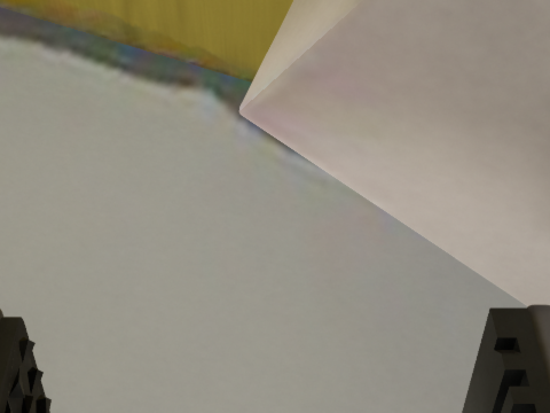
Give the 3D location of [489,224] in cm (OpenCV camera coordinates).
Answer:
(3.1, 0.3, 12.8)

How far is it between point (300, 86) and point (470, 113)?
0.075 ft

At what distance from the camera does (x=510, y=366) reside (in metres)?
0.087

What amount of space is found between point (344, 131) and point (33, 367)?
0.173ft

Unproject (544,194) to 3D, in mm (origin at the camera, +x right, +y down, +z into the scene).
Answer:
(36, -2, 117)

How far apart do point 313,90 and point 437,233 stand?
3.3 centimetres

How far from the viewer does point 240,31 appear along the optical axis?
0.229 m

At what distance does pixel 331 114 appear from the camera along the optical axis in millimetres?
120

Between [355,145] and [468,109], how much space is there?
0.020 meters

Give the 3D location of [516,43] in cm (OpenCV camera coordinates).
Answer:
(2.7, -1.8, 9.7)

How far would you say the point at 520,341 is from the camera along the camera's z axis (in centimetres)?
8.9

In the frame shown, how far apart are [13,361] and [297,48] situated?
0.177ft

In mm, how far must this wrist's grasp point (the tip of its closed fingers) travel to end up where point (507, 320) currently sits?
28

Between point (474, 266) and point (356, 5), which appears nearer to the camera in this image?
point (356, 5)

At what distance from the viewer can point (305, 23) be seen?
0.120m

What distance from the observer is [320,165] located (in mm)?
131

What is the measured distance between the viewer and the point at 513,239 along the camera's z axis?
0.129 meters

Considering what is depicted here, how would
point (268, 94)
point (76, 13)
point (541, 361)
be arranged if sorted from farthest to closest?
1. point (76, 13)
2. point (268, 94)
3. point (541, 361)

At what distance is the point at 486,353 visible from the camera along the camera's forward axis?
0.309 feet

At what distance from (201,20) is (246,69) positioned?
1.9cm

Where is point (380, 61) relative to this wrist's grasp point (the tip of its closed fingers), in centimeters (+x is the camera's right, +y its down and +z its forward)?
(1.4, -3.7, 0.7)

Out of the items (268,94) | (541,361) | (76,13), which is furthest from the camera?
(76,13)

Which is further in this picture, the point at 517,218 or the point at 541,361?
the point at 517,218

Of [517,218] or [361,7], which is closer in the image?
[361,7]

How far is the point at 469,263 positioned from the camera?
0.139 m

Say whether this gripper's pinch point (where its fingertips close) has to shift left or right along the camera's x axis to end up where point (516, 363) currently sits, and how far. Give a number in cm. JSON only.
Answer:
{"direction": "right", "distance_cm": 2.5}
